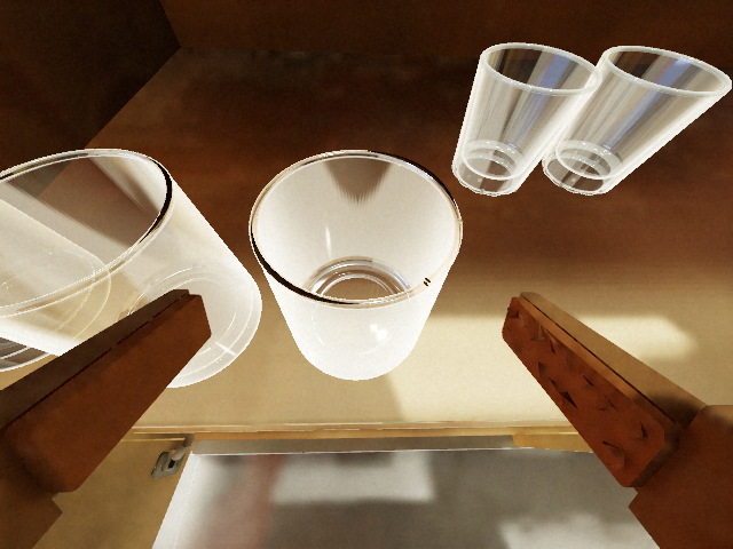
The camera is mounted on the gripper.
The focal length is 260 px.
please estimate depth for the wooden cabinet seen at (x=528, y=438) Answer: 39.4 centimetres
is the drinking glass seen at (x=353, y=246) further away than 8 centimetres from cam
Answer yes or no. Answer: yes
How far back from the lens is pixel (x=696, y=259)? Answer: 19.8 centimetres
